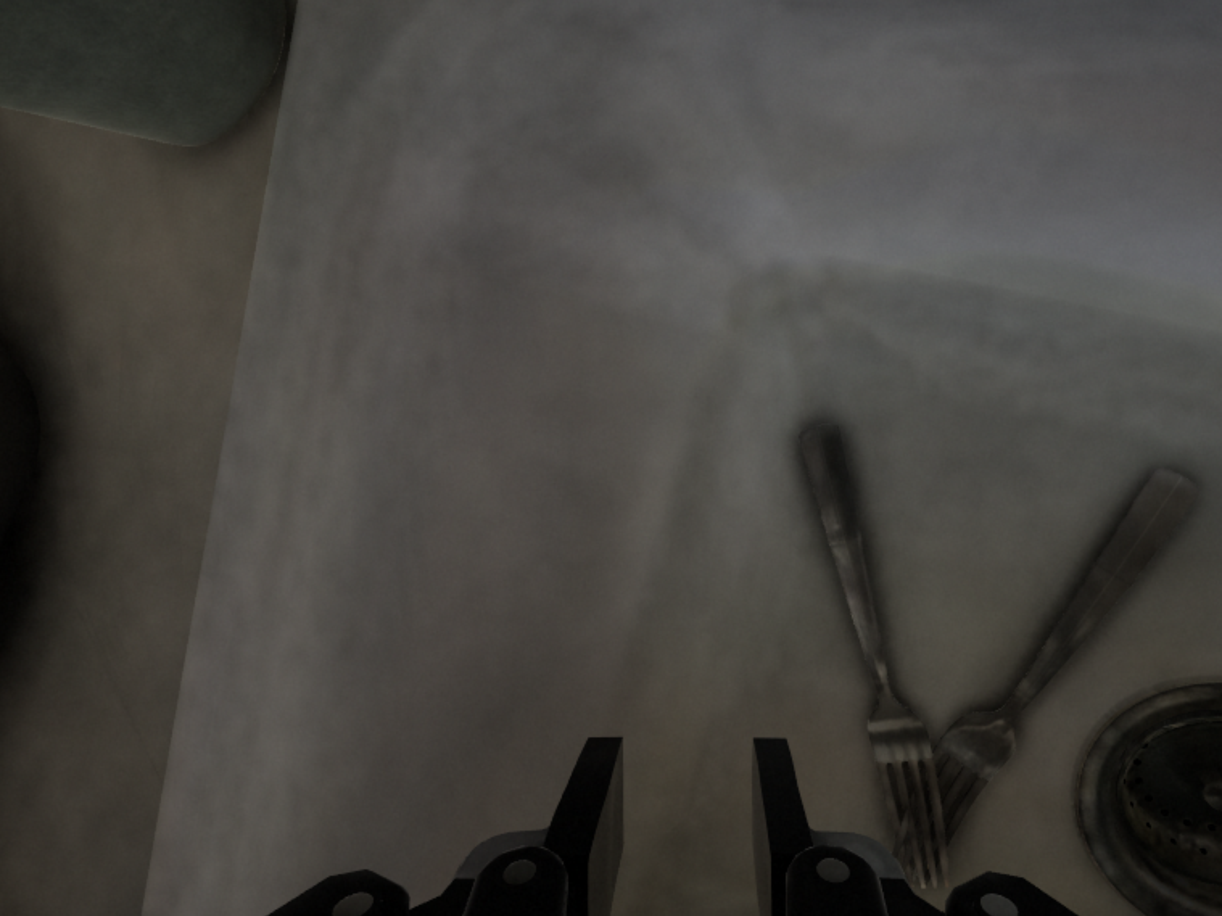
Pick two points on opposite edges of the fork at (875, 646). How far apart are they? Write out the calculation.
True size ≈ 20.3 cm
Endpoints: (819, 425), (936, 886)
Size in pixels = √((936 - 819)² + (886 - 425)²) = 476 px
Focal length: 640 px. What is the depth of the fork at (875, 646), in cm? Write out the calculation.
Depth = focal length · true size / size in pixels = 640 · 20.3 / 476 = 27.3 cm
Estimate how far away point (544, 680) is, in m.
0.226
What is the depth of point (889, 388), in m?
0.291
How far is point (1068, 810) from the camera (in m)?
0.283
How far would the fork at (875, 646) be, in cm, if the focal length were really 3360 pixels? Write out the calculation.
Depth = focal length · true size / size in pixels = 3360 · 20.3 / 476 = 143.3 cm
